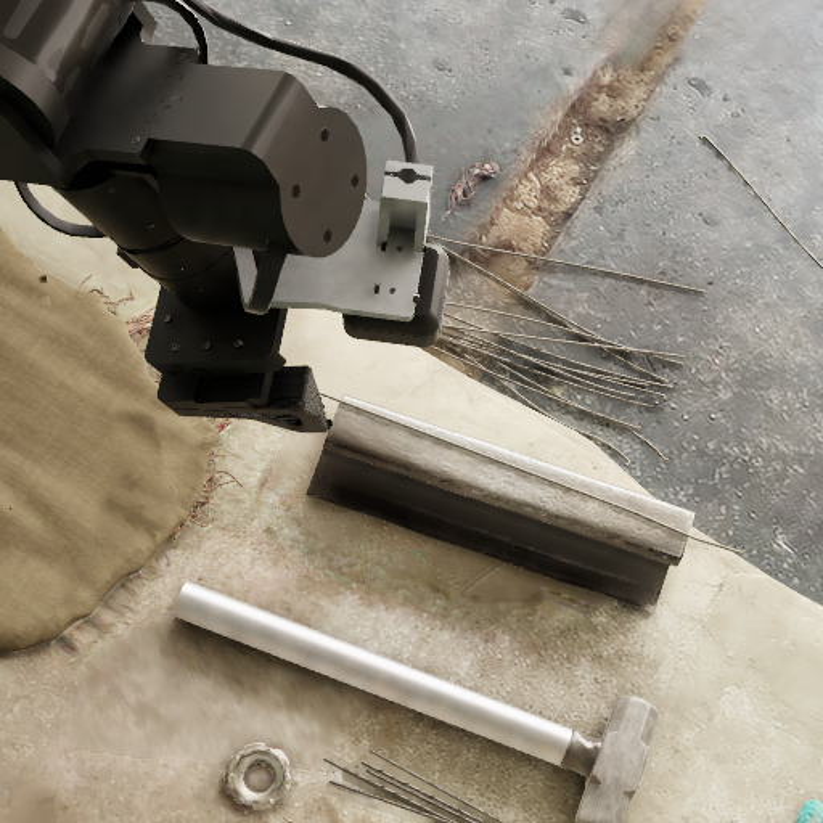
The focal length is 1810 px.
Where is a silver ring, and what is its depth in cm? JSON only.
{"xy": [266, 753], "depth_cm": 110.1}
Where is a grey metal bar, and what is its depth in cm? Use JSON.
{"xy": [407, 481], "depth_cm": 117.6}
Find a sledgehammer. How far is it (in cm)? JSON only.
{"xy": [561, 745], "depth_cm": 109.9}
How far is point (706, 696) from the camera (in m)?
1.15
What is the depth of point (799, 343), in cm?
137.8
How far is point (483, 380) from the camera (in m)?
1.35
